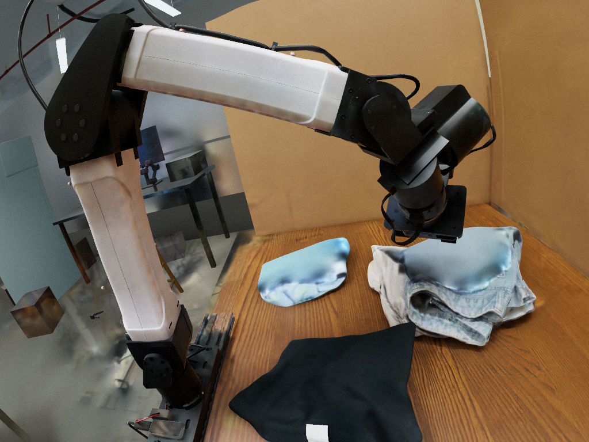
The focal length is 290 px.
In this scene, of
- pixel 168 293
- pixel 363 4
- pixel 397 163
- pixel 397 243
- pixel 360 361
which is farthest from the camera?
pixel 363 4

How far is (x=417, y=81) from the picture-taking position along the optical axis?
25.7 cm

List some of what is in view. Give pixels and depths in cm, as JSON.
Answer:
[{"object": "light blue folded clothes", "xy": [278, 277], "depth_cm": 60.2}, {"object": "light blue denim clothes", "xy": [489, 274], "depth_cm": 38.6}]

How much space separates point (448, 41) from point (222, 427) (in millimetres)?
980

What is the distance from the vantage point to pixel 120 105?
0.210 metres

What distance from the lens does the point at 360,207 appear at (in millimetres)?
831

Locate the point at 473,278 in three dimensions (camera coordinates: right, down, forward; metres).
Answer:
(0.285, 0.091, 0.394)

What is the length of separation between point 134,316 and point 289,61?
28.4cm

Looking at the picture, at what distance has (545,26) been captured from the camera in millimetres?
337

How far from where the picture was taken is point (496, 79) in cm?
57.9

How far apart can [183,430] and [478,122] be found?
485mm

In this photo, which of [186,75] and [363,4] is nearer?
[186,75]

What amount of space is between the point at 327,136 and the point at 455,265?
484 mm

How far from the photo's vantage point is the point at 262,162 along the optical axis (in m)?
0.805

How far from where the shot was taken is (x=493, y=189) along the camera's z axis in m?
0.720

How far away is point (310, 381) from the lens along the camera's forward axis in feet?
1.089

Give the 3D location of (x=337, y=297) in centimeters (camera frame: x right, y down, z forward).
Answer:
(8.4, 15.1, 55.1)

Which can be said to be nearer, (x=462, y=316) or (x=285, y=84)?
(x=285, y=84)
